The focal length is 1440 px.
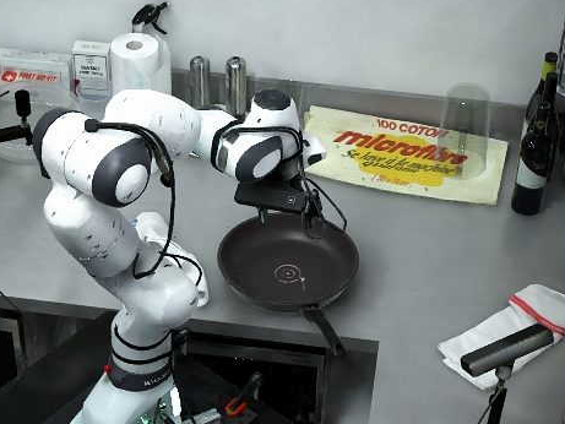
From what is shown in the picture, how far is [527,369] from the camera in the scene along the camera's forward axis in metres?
3.008

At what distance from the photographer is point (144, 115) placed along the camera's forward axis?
232.1 centimetres

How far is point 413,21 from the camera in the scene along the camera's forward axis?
3.488 m

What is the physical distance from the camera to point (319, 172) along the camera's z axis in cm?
350.1

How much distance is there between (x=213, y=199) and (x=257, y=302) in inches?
16.78

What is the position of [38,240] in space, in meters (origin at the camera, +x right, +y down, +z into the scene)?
(-0.559, 0.066, 3.287)

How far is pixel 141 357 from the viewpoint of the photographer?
2.628 meters

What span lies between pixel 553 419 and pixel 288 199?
2.390 ft

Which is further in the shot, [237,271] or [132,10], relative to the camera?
[132,10]

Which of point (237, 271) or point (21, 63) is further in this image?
point (21, 63)

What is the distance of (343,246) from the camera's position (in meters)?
3.247

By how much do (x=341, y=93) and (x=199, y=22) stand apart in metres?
0.399

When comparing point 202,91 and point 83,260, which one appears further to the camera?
point 202,91

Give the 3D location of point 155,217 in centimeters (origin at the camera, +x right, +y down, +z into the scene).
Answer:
(-29.2, 1.3, 328.5)

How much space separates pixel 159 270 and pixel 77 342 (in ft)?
1.786

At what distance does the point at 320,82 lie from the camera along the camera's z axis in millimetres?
3639

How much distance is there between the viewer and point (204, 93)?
3529 mm

